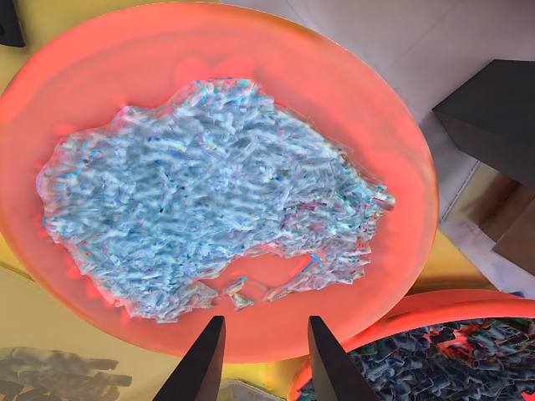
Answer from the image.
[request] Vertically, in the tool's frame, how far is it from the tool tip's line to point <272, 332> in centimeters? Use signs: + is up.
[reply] -7.1
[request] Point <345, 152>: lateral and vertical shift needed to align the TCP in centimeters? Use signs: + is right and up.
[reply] 3.2, 6.1
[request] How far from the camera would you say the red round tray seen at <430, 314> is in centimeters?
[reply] 14.3
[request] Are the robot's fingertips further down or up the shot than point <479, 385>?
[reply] up
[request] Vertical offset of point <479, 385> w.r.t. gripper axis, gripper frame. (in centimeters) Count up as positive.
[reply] -13.2
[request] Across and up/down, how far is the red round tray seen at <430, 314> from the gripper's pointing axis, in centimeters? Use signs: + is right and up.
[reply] 9.5, -3.4
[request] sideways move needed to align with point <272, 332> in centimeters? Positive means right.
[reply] 0.4
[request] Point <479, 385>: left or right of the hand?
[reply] right
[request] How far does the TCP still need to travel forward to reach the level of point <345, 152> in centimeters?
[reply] 3.2
